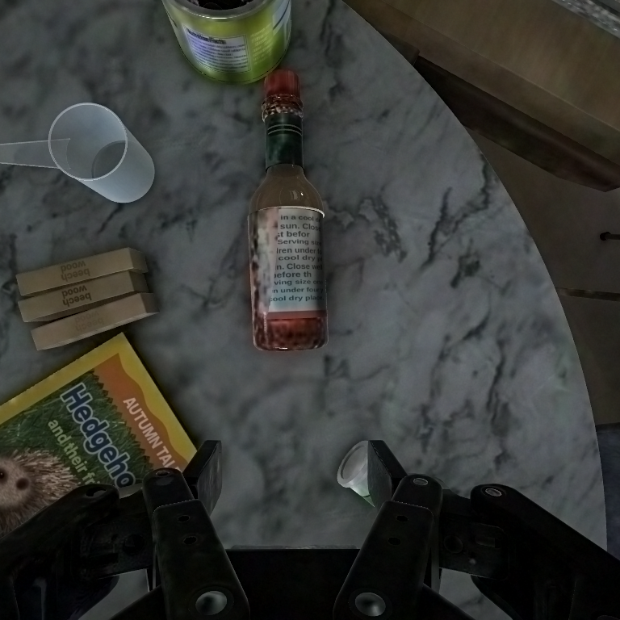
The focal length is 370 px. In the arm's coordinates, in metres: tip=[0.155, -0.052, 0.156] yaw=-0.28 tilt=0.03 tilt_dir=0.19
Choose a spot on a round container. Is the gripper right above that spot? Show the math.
Round container: at (223, 35)
Spot straight below the gripper: (291, 398)
Gap right in the picture ≈ -0.040 m
Gap up in the picture ≈ 0.228 m
Picture right, in the arm's axes = (cos(yaw), sin(yaw)) = (cos(-0.28), sin(-0.28)) = (0.961, -0.276)
Picture up, in the arm's axes = (-sin(yaw), cos(yaw)) = (0.276, 0.961)
Move = gap right × picture right + gap up × picture up = -0.040 × (0.961, -0.276) + 0.228 × (0.276, 0.961) = (0.024, 0.230) m
New position = tip + move = (0.155, -0.052) + (0.024, 0.230) = (0.179, 0.178) m
Length of the move = √(0.024² + 0.230²) = 0.231 m
Lined up (within 0.02 m)? 0.231 ≥ 0.02, so no
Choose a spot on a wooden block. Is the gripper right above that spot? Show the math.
Wooden block: at (136, 263)
Spot straight below the gripper: (291, 398)
Gap right in the picture ≈ -0.104 m
Gap up in the picture ≈ 0.096 m
Picture right, in the arm's axes = (cos(yaw), sin(yaw)) = (cos(-0.28), sin(-0.28)) = (0.961, -0.276)
Picture up, in the arm's axes = (-sin(yaw), cos(yaw)) = (0.276, 0.961)
Move = gap right × picture right + gap up × picture up = -0.104 × (0.961, -0.276) + 0.096 × (0.276, 0.961) = (-0.073, 0.121) m
New position = tip + move = (0.155, -0.052) + (-0.073, 0.121) = (0.082, 0.069) m
Length of the move = √((-0.073)² + 0.121²) = 0.141 m
Lined up (within 0.02 m)? 0.141 ≥ 0.02, so no
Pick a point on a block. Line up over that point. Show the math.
Block: at (62, 333)
Spot straight below the gripper: (291, 398)
Gap right in the picture ≈ -0.149 m
Gap up in the picture ≈ 0.050 m
Picture right, in the arm's axes = (cos(yaw), sin(yaw)) = (cos(-0.28), sin(-0.28)) = (0.961, -0.276)
Picture up, in the arm's axes = (-sin(yaw), cos(yaw)) = (0.276, 0.961)
Move = gap right × picture right + gap up × picture up = -0.149 × (0.961, -0.276) + 0.050 × (0.276, 0.961) = (-0.129, 0.089) m
New position = tip + move = (0.155, -0.052) + (-0.129, 0.089) = (0.026, 0.037) m
Length of the move = √((-0.129)² + 0.089²) = 0.157 m
Already lined up (within 0.02 m)? 0.157 ≥ 0.02, so no
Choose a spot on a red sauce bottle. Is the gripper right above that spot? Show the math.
Red sauce bottle: at (280, 250)
Spot straight below the gripper: (291, 398)
Gap right in the picture ≈ -0.007 m
Gap up in the picture ≈ 0.100 m
Picture right, in the arm's axes = (cos(yaw), sin(yaw)) = (cos(-0.28), sin(-0.28)) = (0.961, -0.276)
Picture up, in the arm's axes = (-sin(yaw), cos(yaw)) = (0.276, 0.961)
Move = gap right × picture right + gap up × picture up = -0.007 × (0.961, -0.276) + 0.100 × (0.276, 0.961) = (0.021, 0.098) m
New position = tip + move = (0.155, -0.052) + (0.021, 0.098) = (0.176, 0.046) m
Length of the move = √(0.021² + 0.098²) = 0.100 m
Lined up (within 0.02 m)? 0.100 ≥ 0.02, so no
